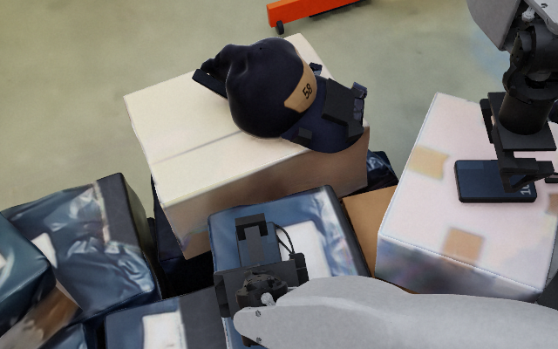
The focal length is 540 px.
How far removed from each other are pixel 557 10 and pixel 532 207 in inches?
12.45

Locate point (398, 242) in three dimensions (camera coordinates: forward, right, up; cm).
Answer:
(78.1, 17.2, -9.8)

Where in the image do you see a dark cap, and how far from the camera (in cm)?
(297, 91), 90.7 cm

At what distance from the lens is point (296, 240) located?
89.5 centimetres

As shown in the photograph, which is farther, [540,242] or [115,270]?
[115,270]

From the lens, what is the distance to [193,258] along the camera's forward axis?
43.02 inches

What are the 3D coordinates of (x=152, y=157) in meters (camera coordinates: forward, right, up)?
(0.987, -0.232, 0.031)

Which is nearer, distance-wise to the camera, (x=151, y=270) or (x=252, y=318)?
(x=252, y=318)

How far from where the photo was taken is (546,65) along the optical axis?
602 mm

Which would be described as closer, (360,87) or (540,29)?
(540,29)

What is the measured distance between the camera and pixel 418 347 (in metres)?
0.495

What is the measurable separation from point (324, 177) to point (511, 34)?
0.464 m

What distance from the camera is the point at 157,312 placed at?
1.023 metres

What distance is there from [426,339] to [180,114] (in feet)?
2.281

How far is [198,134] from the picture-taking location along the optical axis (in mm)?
1011

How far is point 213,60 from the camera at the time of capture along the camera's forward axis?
3.202 feet

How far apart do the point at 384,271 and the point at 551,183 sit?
0.934 feet

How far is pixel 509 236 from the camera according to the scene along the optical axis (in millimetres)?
766
